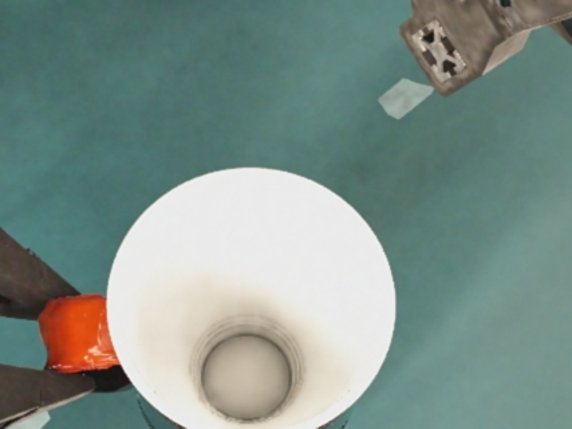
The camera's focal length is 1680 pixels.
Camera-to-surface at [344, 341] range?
508 mm.
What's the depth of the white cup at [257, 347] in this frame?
546 mm.
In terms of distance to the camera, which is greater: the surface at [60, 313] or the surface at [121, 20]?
The surface at [121, 20].
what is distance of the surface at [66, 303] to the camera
492 mm.
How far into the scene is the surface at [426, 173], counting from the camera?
635 mm.
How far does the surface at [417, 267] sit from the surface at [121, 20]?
155 mm.
